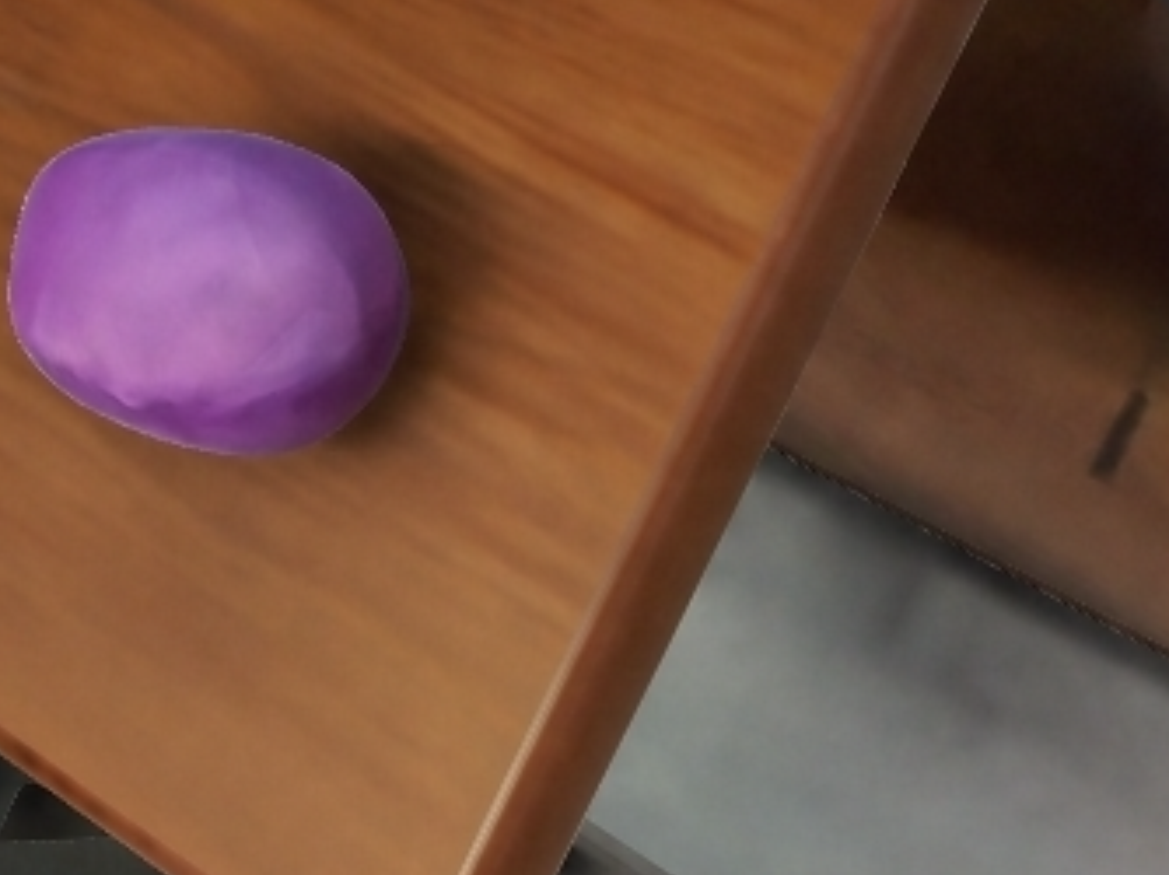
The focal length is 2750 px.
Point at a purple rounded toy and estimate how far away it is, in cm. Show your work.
Location: (190, 253)
Opposite edges: (14, 249), (405, 327)
Size in pixels = sqrt((405 - 14)^2 + (327 - 249)^2) = 399 px
True size ≈ 6.8 cm
Depth = focal length * true size / size in pixels = 2750 * 6.8 / 399 = 46.9 cm
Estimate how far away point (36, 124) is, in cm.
54.0
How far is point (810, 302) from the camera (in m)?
0.459
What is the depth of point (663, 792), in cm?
129.5
